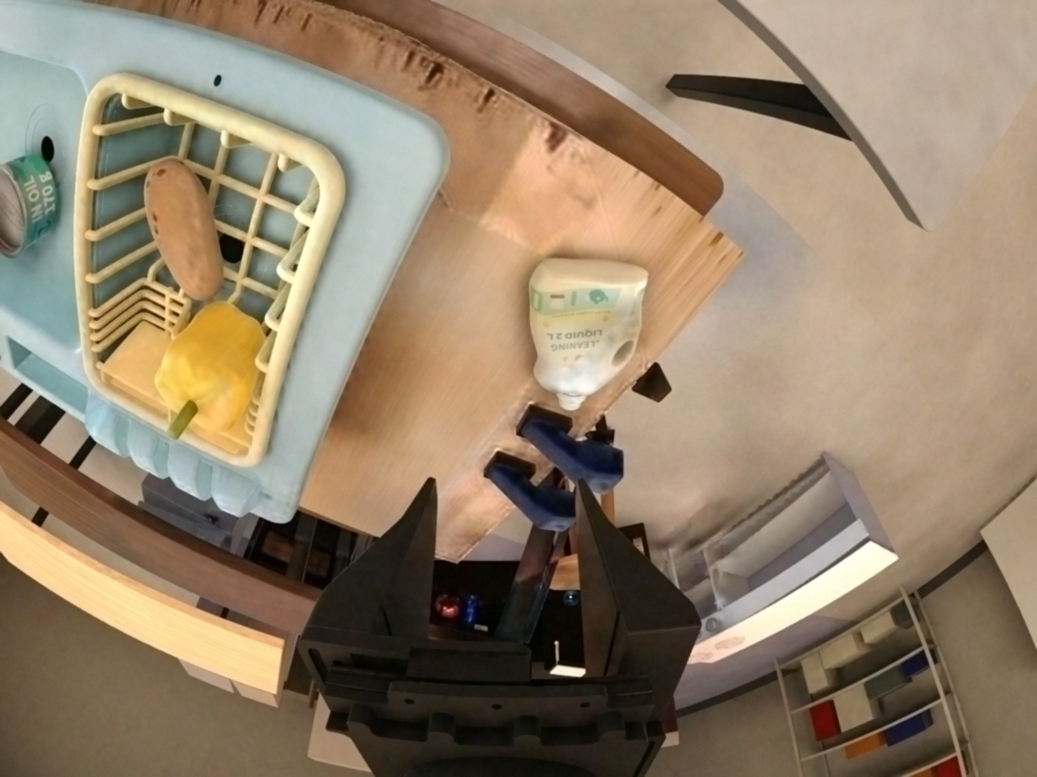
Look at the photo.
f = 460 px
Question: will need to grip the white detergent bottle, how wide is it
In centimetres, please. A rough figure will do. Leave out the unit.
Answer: 6

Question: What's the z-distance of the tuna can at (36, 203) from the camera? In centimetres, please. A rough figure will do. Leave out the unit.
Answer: 15

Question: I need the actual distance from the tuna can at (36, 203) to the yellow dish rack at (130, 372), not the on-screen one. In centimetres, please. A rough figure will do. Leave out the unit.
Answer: 14

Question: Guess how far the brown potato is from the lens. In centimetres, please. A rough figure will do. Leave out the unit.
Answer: 15

